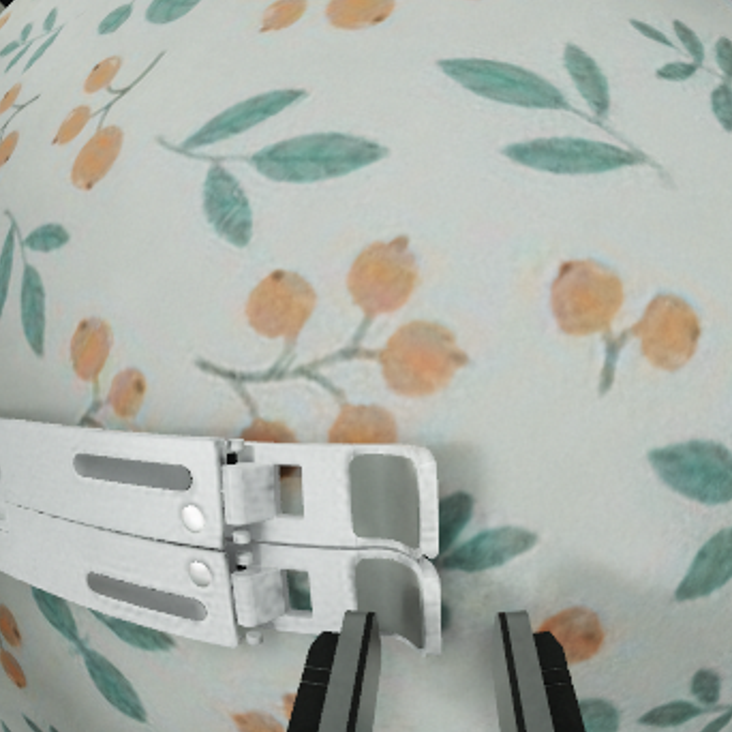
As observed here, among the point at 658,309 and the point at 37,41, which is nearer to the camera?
the point at 658,309

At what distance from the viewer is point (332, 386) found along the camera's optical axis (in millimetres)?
130

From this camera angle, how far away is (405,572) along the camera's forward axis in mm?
112

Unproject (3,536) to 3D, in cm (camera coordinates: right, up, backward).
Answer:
(-14.0, -6.6, -13.0)

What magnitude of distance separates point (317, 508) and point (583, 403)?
0.079 m

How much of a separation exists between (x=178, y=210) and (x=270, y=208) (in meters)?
0.036

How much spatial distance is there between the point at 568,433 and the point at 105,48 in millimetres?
260

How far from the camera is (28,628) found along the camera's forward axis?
0.147m

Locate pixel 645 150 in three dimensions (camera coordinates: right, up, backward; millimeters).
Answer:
(91, 71, -119)

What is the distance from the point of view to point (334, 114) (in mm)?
138

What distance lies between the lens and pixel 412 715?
0.389 feet

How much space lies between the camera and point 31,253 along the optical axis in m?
0.157

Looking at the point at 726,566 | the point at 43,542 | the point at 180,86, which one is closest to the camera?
the point at 726,566

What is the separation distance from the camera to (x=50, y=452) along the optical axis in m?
0.127

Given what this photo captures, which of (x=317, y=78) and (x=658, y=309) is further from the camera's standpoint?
(x=317, y=78)

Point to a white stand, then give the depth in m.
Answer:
(135, 521), 0.119 m

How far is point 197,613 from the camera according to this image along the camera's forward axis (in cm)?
11.4

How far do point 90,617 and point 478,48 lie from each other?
257mm
